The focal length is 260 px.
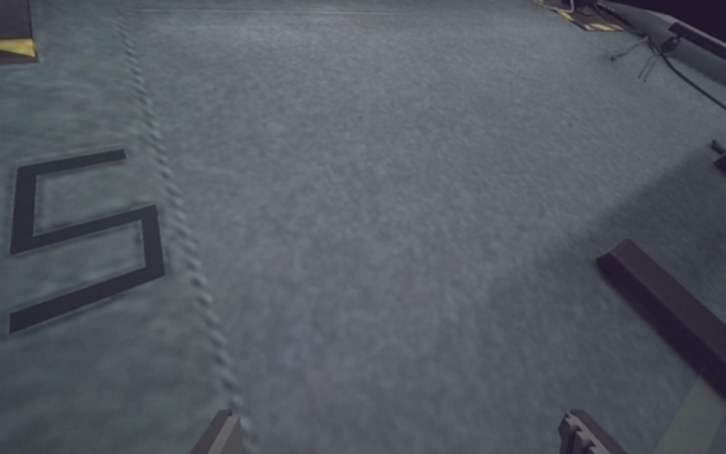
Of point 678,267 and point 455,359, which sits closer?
point 455,359

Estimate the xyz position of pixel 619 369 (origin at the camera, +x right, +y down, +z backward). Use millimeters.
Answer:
(300, 167, -303)

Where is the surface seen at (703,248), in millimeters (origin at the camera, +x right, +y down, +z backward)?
(603, 39, -457)

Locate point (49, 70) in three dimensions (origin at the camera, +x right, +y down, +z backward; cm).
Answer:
(-45.4, -22.7, -37.4)

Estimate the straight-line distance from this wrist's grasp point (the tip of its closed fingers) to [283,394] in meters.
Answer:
0.193

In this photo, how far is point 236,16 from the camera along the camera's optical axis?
565 mm

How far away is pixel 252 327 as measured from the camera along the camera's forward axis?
0.250 meters

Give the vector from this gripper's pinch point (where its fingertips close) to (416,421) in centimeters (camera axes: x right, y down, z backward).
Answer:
(3.8, 11.8, -16.1)

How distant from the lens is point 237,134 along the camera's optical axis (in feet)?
1.247

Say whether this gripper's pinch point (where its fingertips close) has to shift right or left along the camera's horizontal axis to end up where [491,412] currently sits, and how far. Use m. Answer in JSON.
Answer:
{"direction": "right", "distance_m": 0.114}

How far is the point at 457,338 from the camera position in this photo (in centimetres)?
28.4

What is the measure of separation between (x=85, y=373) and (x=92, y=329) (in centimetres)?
3.5

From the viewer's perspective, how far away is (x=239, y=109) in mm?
410

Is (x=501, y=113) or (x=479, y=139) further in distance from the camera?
(x=501, y=113)

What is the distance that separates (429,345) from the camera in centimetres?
27.4

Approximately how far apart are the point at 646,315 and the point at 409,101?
50.4 cm

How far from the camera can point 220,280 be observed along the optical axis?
0.876ft

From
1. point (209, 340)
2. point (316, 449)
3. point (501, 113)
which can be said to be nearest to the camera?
point (316, 449)

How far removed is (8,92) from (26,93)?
0.060 feet

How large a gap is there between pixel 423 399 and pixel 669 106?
1.184 meters

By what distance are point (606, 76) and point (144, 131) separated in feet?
4.057

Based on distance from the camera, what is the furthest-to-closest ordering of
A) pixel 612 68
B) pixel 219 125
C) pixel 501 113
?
pixel 612 68
pixel 501 113
pixel 219 125

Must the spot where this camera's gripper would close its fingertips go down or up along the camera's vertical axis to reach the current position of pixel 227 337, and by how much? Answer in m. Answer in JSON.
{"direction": "down", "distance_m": 0.044}

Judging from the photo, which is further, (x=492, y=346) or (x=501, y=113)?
(x=501, y=113)

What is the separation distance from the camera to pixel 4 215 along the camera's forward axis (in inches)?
10.20

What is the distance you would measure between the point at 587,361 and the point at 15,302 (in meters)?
0.575

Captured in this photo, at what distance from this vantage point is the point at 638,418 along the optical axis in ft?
0.910
